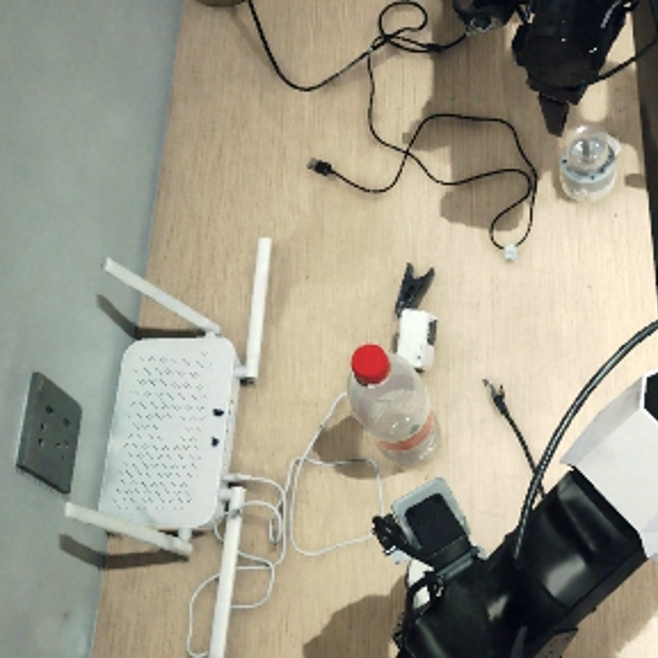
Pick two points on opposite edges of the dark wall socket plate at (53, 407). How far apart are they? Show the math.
Real size ≈ 8.7 cm
Edge pixels: (41, 481), (57, 386)
Apparent size = sqrt((57 - 41)^2 + (481 - 386)^2) = 96 px
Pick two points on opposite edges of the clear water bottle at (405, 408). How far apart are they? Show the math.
Real size ≈ 6.3 cm
Edge pixels: (365, 431), (429, 395)
Apparent size = sqrt((429 - 365)^2 + (431 - 395)^2) = 73 px
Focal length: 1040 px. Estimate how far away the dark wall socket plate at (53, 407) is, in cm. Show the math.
Distance from the camera = focal length * real size / apparent size = 1040 * 8.7 / 96 = 94.2 cm
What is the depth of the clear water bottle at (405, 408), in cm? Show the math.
Distance from the camera = focal length * real size / apparent size = 1040 * 6.3 / 73 = 89.8 cm
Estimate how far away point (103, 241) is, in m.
1.071
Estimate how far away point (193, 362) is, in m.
1.061
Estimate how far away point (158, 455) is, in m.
1.023
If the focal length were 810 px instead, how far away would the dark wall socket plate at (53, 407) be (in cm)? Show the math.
Distance from the camera = focal length * real size / apparent size = 810 * 8.7 / 96 = 73.4 cm
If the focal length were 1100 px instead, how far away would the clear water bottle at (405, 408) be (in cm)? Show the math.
Distance from the camera = focal length * real size / apparent size = 1100 * 6.3 / 73 = 94.9 cm
